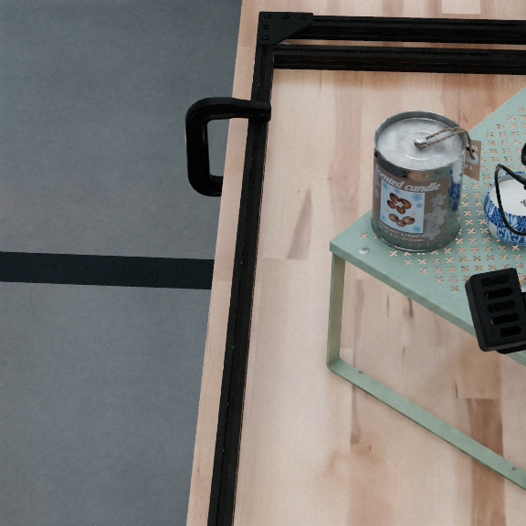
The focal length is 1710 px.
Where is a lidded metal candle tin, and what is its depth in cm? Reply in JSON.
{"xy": [409, 198], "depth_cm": 138.2}
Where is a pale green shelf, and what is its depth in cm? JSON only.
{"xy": [391, 273], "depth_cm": 140.5}
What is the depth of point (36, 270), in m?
2.791
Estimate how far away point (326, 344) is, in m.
1.555
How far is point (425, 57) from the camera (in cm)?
183.7
